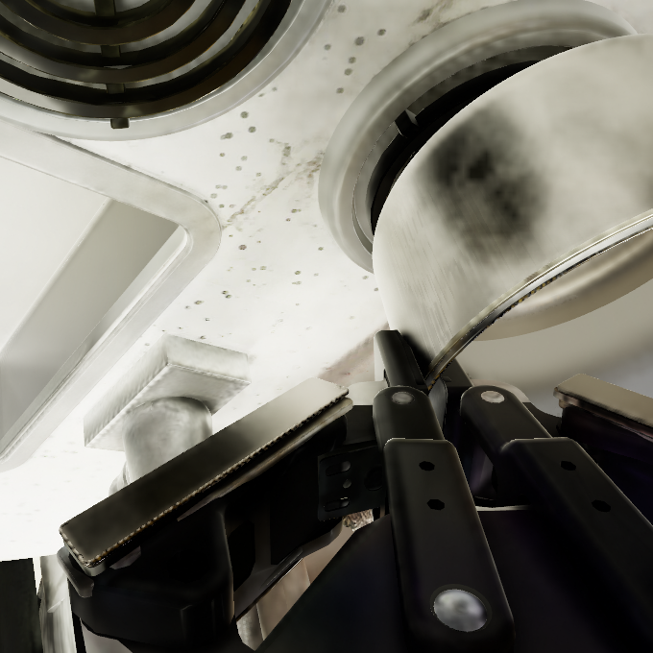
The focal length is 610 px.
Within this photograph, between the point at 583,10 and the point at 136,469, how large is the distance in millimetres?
263

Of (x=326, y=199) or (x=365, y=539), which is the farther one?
(x=326, y=199)

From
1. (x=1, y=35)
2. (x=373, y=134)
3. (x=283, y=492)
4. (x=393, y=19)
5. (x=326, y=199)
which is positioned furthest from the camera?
(x=326, y=199)

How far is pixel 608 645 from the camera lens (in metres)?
0.076

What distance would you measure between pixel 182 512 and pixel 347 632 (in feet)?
0.096

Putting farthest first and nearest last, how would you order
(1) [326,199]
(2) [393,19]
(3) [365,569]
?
(1) [326,199] → (2) [393,19] → (3) [365,569]

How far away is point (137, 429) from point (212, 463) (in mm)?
218

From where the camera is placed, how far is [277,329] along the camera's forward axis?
31.4 cm

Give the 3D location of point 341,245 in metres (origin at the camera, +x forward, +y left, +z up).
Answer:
(0.256, -0.006, 0.035)

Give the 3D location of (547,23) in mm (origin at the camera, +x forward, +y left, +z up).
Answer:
(192, -70, 97)

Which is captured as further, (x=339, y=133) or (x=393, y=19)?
(x=339, y=133)

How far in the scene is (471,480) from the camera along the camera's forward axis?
13.0 centimetres

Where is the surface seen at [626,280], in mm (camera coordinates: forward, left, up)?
(232, -110, 17)

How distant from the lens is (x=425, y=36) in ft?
0.640

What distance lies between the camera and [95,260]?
0.303 m

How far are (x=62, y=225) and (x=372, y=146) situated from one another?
0.179 m

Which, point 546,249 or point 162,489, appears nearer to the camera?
point 162,489

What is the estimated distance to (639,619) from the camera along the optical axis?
0.074 metres

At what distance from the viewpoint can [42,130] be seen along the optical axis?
0.175 metres

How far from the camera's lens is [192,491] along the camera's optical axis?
0.090m

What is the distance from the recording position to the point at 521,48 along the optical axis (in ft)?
0.645

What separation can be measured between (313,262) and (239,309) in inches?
1.75
